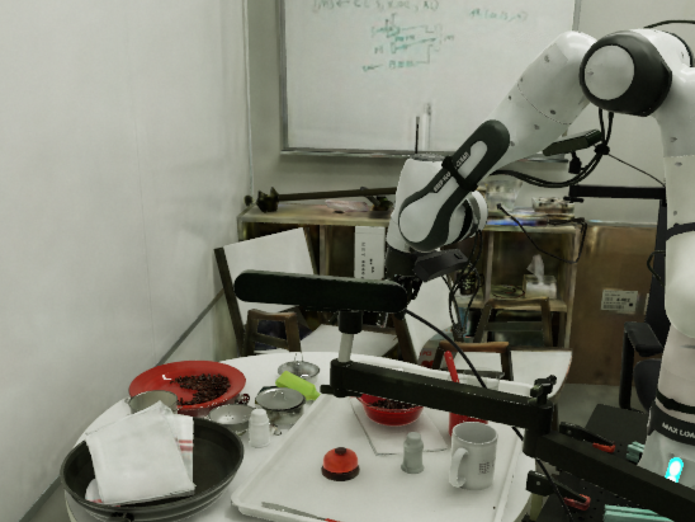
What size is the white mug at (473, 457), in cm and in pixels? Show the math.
Physical span: about 12.4 cm
Endpoints: (471, 490), (476, 421)
Span in the image = sqrt((476 - 471)^2 + (490 - 421)^2) = 69 px
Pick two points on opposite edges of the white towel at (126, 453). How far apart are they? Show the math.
Physical span: about 16.9 cm
Endpoints: (91, 455), (192, 451)
Span in the image = sqrt((192 - 91)^2 + (455 - 451)^2) = 101 px
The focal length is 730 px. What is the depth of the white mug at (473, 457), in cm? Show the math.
Distance from the camera = focal length * physical span / span in the image = 730 * 12.4 / 69 = 131.2 cm
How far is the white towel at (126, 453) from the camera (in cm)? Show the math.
Distance from the camera = focal length * physical span / span in the image = 730 * 16.9 / 101 = 122.1 cm
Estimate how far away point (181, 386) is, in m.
1.676
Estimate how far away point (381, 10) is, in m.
3.023
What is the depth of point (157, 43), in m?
2.089
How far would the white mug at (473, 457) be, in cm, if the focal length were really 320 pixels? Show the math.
Distance from the camera = focal length * physical span / span in the image = 320 * 12.4 / 69 = 57.5 cm
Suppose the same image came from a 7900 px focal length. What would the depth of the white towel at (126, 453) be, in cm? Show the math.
Distance from the camera = focal length * physical span / span in the image = 7900 * 16.9 / 101 = 1321.9 cm
